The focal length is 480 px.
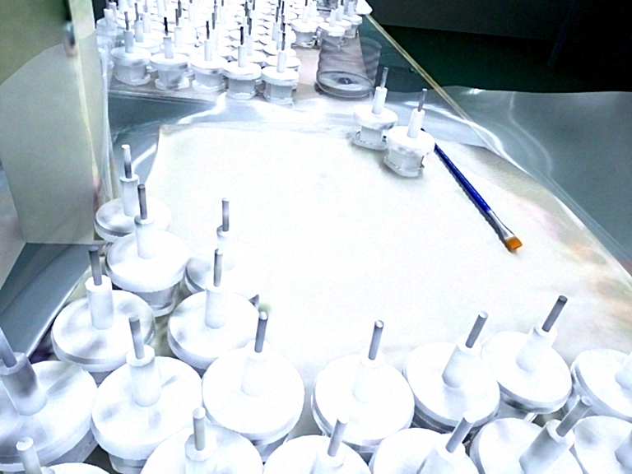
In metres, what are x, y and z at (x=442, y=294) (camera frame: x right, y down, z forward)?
(0.068, 0.031, 0.257)

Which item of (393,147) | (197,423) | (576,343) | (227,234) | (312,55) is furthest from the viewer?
(312,55)

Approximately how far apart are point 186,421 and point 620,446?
142mm

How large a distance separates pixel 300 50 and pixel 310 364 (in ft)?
1.642

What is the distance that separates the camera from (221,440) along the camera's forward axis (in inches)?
5.80

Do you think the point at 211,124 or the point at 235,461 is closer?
the point at 235,461

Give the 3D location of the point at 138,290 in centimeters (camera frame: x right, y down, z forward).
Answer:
(-7.5, 2.3, 20.4)

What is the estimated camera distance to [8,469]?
13.8 centimetres

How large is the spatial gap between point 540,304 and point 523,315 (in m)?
0.016

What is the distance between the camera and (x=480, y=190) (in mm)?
357

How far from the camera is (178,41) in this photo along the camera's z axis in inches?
18.56

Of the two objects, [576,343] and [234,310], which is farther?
[576,343]

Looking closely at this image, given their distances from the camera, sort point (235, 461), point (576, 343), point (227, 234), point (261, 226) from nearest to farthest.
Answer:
point (235, 461) < point (227, 234) < point (576, 343) < point (261, 226)

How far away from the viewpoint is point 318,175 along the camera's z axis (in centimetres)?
34.6

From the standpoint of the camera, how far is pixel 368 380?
15.7 cm

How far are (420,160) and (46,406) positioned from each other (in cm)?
29.1

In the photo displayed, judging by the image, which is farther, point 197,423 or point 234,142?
point 234,142

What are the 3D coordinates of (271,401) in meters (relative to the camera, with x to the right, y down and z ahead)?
(-0.015, 0.055, 0.161)

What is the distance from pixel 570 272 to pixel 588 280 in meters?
0.010

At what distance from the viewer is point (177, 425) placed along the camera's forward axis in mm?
150

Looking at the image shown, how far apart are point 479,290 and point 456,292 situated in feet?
0.047

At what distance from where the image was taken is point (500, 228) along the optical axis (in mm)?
308

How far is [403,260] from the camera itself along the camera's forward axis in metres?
0.277
